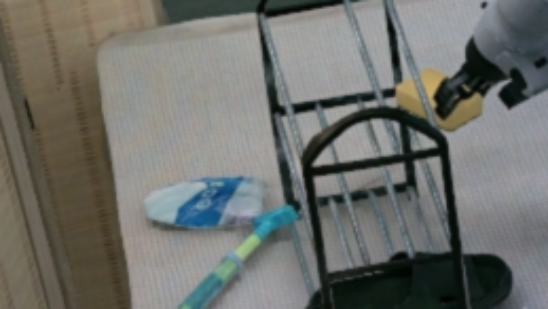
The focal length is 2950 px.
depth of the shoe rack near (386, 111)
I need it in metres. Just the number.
3.62
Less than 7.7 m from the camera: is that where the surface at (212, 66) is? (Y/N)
Y
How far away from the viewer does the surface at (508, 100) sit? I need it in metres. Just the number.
3.79
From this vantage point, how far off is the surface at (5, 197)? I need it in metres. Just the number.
3.01
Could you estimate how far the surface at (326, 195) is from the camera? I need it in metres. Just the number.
4.22
